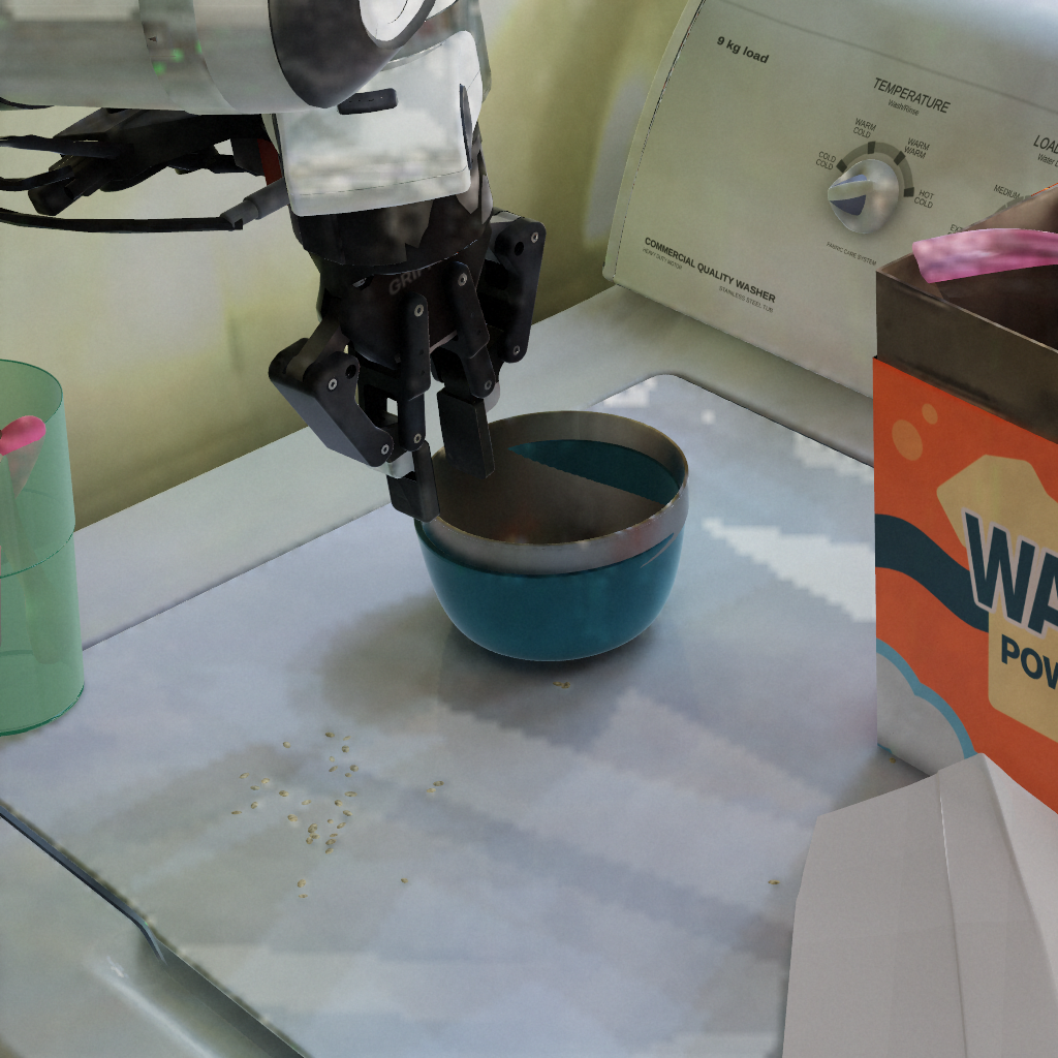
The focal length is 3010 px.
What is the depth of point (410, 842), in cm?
118.2
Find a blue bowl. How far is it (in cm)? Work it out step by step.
Position in the image: (543, 618)
Opposite edges: (434, 588), (670, 593)
Span in pixels = sqrt((670 - 434)^2 + (593 - 588)^2) = 236 px
Actual span: about 10.1 cm
Distance from the camera = focal length * actual span / span in pixels = 3010 * 10.1 / 236 = 128.8 cm
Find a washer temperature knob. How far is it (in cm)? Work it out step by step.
Position in the image: (872, 209)
Opposite edges: (840, 219), (894, 173)
Span in pixels = sqrt((894 - 840)^2 + (219 - 173)^2) = 71 px
Actual span: about 3.5 cm
Distance from the camera = focal length * actual span / span in pixels = 3010 * 3.5 / 71 = 148.4 cm
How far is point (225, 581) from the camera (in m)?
1.37
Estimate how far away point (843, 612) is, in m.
1.30
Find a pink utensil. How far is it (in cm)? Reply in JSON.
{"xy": [16, 435], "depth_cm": 119.3}
